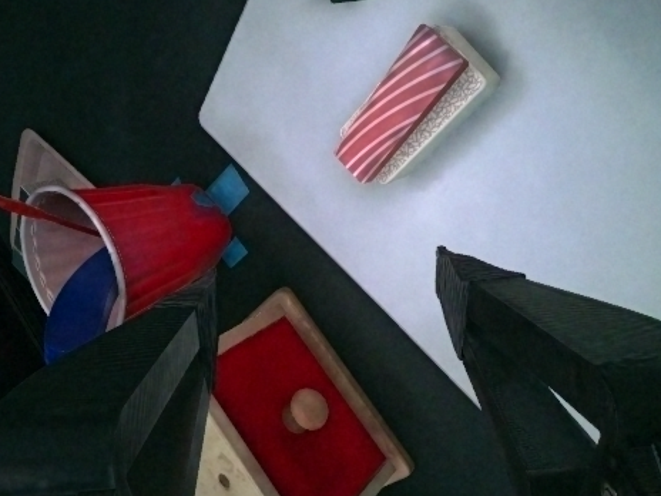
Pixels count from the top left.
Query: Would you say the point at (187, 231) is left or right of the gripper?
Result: My answer: left.
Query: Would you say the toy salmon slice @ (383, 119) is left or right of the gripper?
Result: My answer: right.
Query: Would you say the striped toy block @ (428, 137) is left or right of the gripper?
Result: My answer: right.
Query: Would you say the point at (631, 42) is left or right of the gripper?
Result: My answer: right.
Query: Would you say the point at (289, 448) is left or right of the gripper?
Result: My answer: left.
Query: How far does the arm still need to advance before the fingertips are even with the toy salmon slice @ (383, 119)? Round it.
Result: Roughly 13 cm.
